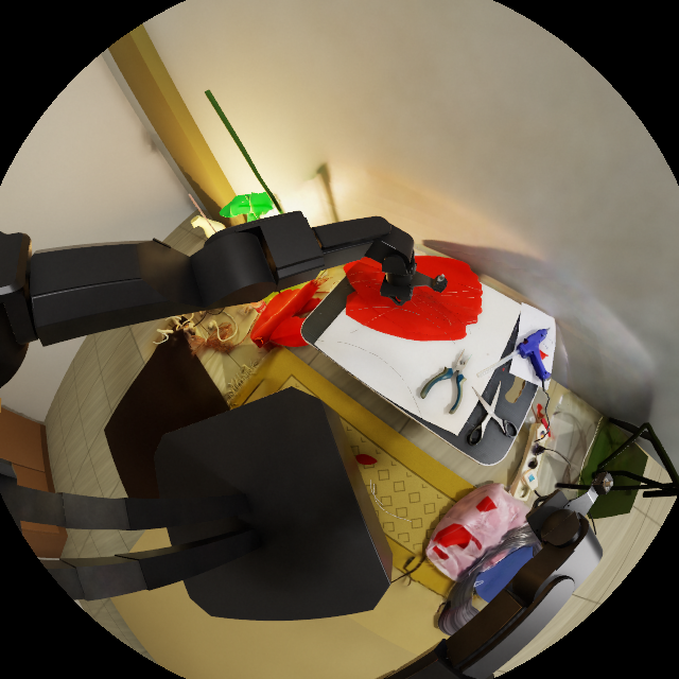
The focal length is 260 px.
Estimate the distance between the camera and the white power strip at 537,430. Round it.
23 inches.
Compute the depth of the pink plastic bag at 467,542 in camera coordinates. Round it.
20 inches.
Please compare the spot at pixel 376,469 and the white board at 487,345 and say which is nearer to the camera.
The white board at 487,345.
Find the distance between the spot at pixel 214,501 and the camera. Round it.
16 inches.
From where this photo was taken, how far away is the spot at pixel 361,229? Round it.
16 inches.
